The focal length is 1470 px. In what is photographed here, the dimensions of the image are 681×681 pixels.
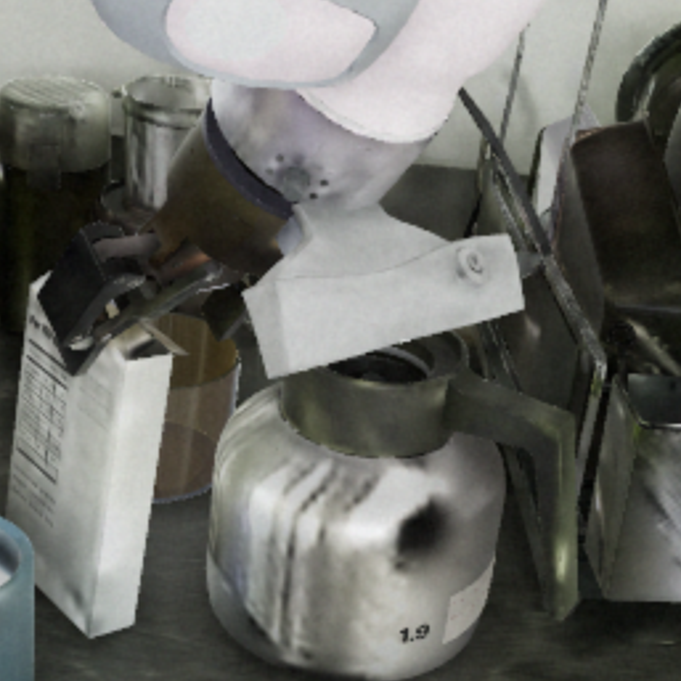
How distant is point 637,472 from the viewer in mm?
756

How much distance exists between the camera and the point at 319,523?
0.75 meters

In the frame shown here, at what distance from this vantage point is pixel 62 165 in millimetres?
1046

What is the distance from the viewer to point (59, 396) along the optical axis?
0.79 metres

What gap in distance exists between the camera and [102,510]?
2.531ft

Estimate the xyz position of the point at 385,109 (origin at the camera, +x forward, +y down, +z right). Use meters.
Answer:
(0.558, -0.088, 0.017)

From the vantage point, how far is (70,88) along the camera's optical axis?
3.497ft

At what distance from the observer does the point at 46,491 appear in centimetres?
81.3

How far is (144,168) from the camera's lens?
100.9cm
